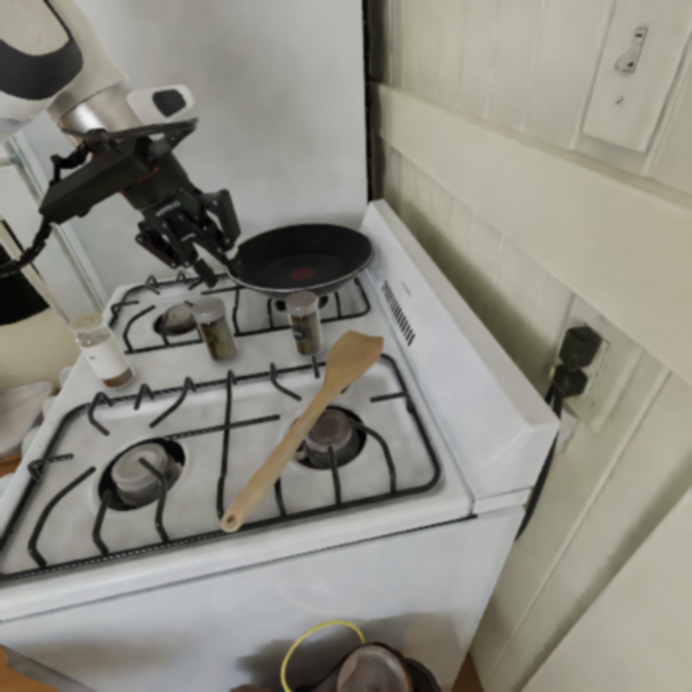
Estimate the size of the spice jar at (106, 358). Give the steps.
Physical size ≈ 11.1 cm
Opposite edges: (81, 314), (122, 386)
Size in the image = √((122 − 81)² + (386 − 314)²) = 83 px
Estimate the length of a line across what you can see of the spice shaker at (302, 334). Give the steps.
Physical size ≈ 4.3 cm
Opposite edges: (291, 336), (321, 332)
Size in the image = √((321 − 291)² + (336 − 332)²) = 30 px
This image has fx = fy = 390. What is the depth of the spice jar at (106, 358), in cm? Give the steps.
Distance = focal length × physical size ÷ size in the image = 390 × 11.1 ÷ 83 = 52.2 cm
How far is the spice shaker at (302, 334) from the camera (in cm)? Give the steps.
Distance = focal length × physical size ÷ size in the image = 390 × 4.3 ÷ 30 = 55.9 cm
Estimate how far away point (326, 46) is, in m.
0.699
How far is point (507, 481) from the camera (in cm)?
38.5
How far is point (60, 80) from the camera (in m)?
0.325
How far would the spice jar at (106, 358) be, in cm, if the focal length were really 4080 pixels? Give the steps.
Distance = focal length × physical size ÷ size in the image = 4080 × 11.1 ÷ 83 = 545.6 cm
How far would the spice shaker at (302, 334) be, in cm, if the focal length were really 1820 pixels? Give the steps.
Distance = focal length × physical size ÷ size in the image = 1820 × 4.3 ÷ 30 = 260.9 cm
